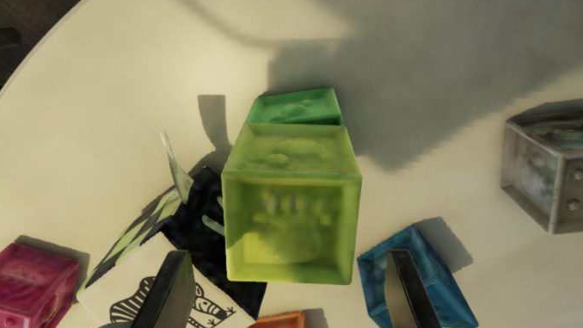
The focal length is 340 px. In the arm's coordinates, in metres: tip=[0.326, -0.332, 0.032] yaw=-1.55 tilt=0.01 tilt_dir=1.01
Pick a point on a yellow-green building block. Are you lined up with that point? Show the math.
Yellow-green building block: pixel (297, 207)
Spot straight below the gripper: (290, 235)
Error right in the picture ~ 0.002 m
Error up in the picture ~ 0.012 m
Picture right, in the arm's axes = (cos(yaw), sin(yaw)) = (cos(-1.55), sin(-1.55)) = (0.021, -1.000)
Picture up, in the arm's axes = (-sin(yaw), cos(yaw)) = (1.000, 0.021)
Move = error right * picture right + error up * picture up = 0.002 * (0.021, -1.000) + 0.012 * (1.000, 0.021) = (0.012, -0.002) m
Goal = tip + move = (0.326, -0.332) + (0.012, -0.002) = (0.338, -0.334) m
Length of the move = sqrt(0.012**2 + (-0.002)**2) = 0.012 m
Lined up (within 0.02 m)? 0.012 < 0.02, so yes
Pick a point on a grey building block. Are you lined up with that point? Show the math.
Grey building block: pixel (560, 179)
Spot straight below the gripper: (290, 235)
Error right in the picture ~ 0.148 m
Error up in the picture ~ -0.004 m
Picture right, in the arm's axes = (cos(yaw), sin(yaw)) = (cos(-1.55), sin(-1.55)) = (0.021, -1.000)
Picture up, in the arm's axes = (-sin(yaw), cos(yaw)) = (1.000, 0.021)
Move = error right * picture right + error up * picture up = 0.148 * (0.021, -1.000) + (-0.004) * (1.000, 0.021) = (-0.001, -0.148) m
Goal = tip + move = (0.326, -0.332) + (-0.001, -0.148) = (0.325, -0.480) m
Length of the move = sqrt((-0.001)**2 + (-0.148)**2) = 0.148 m
Lined up (within 0.02 m)? 0.148 >= 0.02, so no
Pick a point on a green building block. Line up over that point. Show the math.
Green building block: pixel (305, 102)
Spot straight below the gripper: (290, 235)
Error right in the picture ~ 0.007 m
Error up in the picture ~ 0.030 m
Picture right, in the arm's axes = (cos(yaw), sin(yaw)) = (cos(-1.55), sin(-1.55)) = (0.021, -1.000)
Picture up, in the arm's axes = (-sin(yaw), cos(yaw)) = (1.000, 0.021)
Move = error right * picture right + error up * picture up = 0.007 * (0.021, -1.000) + 0.030 * (1.000, 0.021) = (0.030, -0.006) m
Goal = tip + move = (0.326, -0.332) + (0.030, -0.006) = (0.356, -0.338) m
Length of the move = sqrt(0.030**2 + (-0.006)**2) = 0.031 m
Already lined up (within 0.02 m)? 0.031 >= 0.02, so no
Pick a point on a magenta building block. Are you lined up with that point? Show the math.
Magenta building block: pixel (14, 310)
Spot straight below the gripper: (290, 235)
Error right in the picture ~ -0.190 m
Error up in the picture ~ -0.107 m
Picture right, in the arm's axes = (cos(yaw), sin(yaw)) = (cos(-1.55), sin(-1.55)) = (0.021, -1.000)
Picture up, in the arm's axes = (-sin(yaw), cos(yaw)) = (1.000, 0.021)
Move = error right * picture right + error up * picture up = -0.190 * (0.021, -1.000) + (-0.107) * (1.000, 0.021) = (-0.111, 0.188) m
Goal = tip + move = (0.326, -0.332) + (-0.111, 0.188) = (0.215, -0.144) m
Length of the move = sqrt((-0.111)**2 + 0.188**2) = 0.218 m
Lined up (within 0.02 m)? 0.218 >= 0.02, so no
